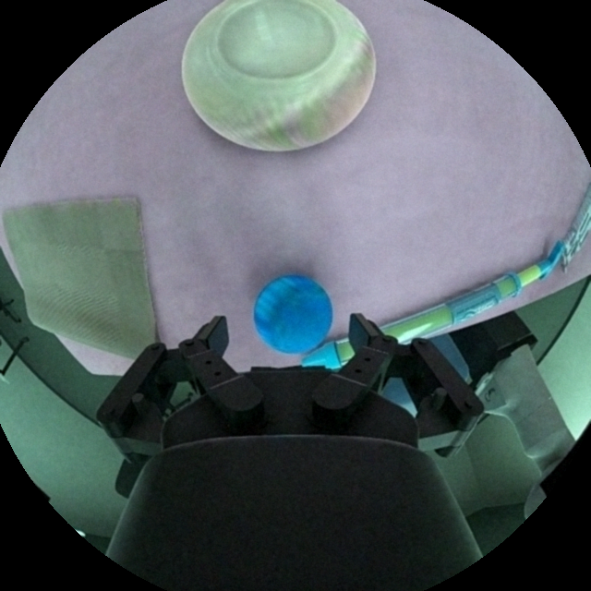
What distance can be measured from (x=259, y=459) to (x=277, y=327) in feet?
0.42

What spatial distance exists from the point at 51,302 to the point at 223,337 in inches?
12.56

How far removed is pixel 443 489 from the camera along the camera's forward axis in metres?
0.02

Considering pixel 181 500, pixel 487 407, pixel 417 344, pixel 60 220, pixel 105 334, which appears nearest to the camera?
pixel 181 500

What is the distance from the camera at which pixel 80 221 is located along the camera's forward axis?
5.37 inches

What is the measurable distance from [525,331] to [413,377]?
1.736ft

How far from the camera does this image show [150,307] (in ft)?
0.67

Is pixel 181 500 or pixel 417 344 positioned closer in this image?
pixel 181 500

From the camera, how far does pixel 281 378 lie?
80 mm

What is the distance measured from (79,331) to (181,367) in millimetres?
271

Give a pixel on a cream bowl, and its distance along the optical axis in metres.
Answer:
(255,48), 0.051 metres

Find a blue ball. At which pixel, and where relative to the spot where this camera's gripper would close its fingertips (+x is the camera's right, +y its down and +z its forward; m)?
[292, 300], offset (0.003, -0.017, -0.004)

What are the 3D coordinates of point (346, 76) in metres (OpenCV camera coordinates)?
(0.023, -0.098, 0.063)

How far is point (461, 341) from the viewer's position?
0.46 m

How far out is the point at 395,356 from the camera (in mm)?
99

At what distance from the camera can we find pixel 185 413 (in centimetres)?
5.9

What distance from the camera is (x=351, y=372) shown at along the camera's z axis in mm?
73

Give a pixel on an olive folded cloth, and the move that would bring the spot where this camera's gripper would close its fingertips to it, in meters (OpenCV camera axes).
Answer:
[86, 283], offset (-0.241, -0.034, 0.024)

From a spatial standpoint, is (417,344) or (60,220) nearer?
(417,344)

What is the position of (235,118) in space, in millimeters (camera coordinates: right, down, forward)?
(-29, -85, 80)
